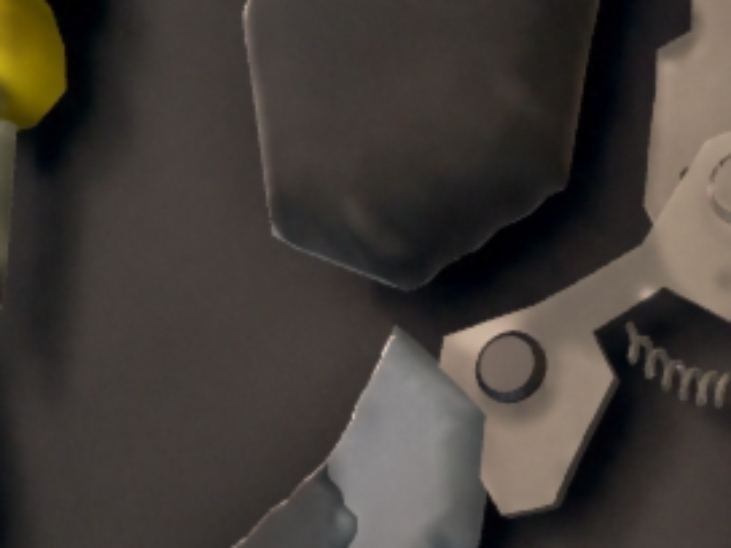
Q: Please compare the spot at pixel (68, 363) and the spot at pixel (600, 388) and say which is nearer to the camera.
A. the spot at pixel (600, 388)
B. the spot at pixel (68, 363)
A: A.
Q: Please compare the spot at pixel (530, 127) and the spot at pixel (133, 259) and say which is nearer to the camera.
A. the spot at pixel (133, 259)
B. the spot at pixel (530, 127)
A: B.
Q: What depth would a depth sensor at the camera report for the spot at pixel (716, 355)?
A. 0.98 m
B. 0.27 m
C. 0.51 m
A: B.
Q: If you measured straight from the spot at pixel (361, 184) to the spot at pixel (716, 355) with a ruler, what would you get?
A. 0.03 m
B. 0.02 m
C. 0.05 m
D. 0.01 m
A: C.
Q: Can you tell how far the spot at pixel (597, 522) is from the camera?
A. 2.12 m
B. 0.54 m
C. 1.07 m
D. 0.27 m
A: D.
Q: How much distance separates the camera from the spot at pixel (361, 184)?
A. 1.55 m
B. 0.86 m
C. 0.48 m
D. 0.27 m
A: D.
